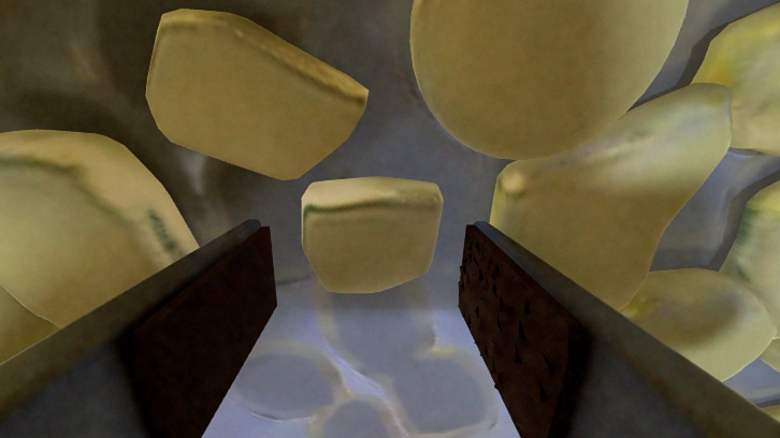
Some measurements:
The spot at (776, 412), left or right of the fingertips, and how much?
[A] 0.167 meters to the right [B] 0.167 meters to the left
[A] 0.167 meters to the right
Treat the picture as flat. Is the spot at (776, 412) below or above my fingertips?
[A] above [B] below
[B] below
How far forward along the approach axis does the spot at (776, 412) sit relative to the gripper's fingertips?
0.018 meters
